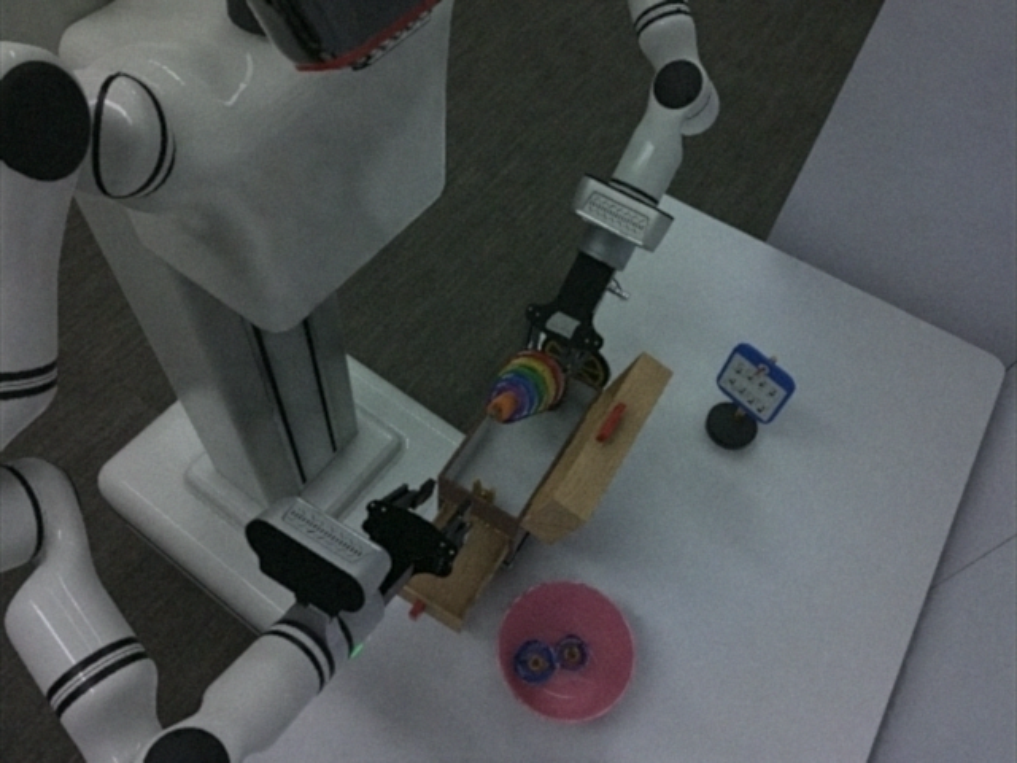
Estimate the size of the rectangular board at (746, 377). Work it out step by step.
Real span ≈ 8.7 cm
Edges: (726, 361), (783, 405)
Apparent span = √((783 - 726)² + (405 - 361)²) = 72 px
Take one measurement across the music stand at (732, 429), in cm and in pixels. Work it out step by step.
Real span ≈ 7.1 cm
Edges: (708, 410), (751, 444)
Apparent span = √((751 - 708)² + (444 - 410)²) = 55 px
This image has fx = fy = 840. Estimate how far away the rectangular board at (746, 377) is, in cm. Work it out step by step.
Depth = focal length × real span / apparent span = 840 × 8.7 / 72 = 101.5 cm
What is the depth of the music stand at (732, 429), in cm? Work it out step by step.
Depth = focal length × real span / apparent span = 840 × 7.1 / 55 = 108.4 cm
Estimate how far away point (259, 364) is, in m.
1.106
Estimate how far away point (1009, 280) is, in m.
1.163
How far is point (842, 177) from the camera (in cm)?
120.0
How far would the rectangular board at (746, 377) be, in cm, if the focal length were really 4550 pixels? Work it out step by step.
Depth = focal length × real span / apparent span = 4550 × 8.7 / 72 = 549.8 cm
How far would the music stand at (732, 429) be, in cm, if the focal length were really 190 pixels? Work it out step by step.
Depth = focal length × real span / apparent span = 190 × 7.1 / 55 = 24.5 cm
